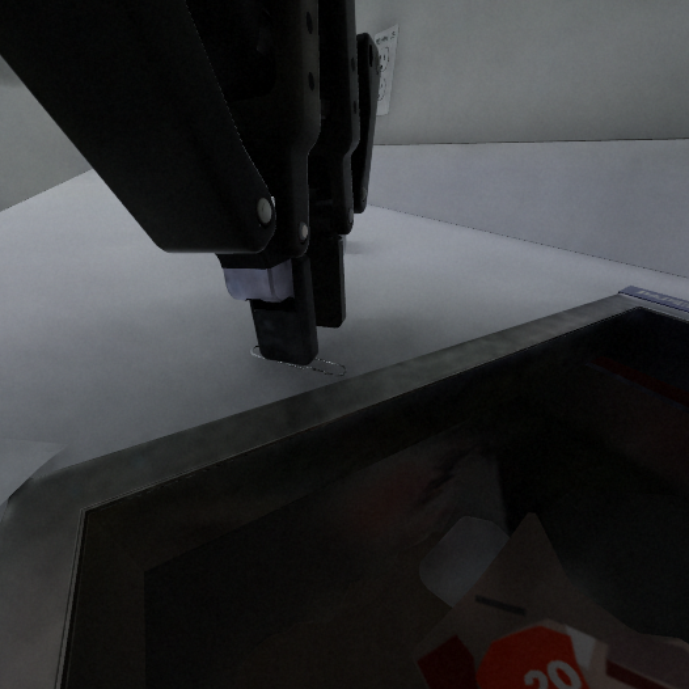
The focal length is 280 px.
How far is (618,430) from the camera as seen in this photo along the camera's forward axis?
0.32 m

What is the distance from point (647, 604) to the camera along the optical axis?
0.25m

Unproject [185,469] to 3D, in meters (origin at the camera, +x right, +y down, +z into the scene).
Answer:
(-0.047, 0.037, 0.075)

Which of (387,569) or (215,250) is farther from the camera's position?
(387,569)

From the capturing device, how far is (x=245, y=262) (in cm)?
7.4

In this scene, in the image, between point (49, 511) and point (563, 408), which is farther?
point (563, 408)

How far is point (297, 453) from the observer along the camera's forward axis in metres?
0.10

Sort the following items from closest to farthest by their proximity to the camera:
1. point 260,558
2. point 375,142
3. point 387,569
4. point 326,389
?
point 326,389
point 260,558
point 387,569
point 375,142

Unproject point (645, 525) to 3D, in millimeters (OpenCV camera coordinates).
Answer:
(283, 176, 277)

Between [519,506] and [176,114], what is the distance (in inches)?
21.52

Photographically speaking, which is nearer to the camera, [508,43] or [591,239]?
[591,239]

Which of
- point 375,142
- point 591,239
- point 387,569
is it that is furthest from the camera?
point 375,142

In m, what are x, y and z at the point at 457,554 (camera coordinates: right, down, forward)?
(0.165, 0.318, 0.408)

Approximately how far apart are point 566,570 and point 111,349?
0.44 metres

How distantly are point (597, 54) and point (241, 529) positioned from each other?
57.8 centimetres

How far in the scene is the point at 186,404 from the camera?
100 mm

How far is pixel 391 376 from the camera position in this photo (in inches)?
4.76

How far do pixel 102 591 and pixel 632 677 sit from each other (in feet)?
1.06

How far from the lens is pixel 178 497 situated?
0.251ft

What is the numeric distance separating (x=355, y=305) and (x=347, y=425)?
9.9cm

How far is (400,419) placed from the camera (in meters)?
0.12

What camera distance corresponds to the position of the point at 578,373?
0.35 m
